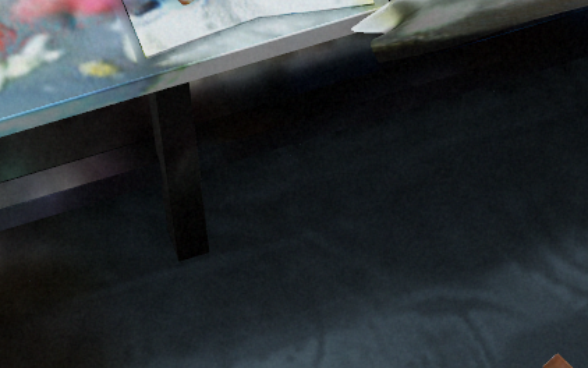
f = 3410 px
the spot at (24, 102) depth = 4.39m
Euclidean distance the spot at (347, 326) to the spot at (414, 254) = 0.16m
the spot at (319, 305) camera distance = 5.12m
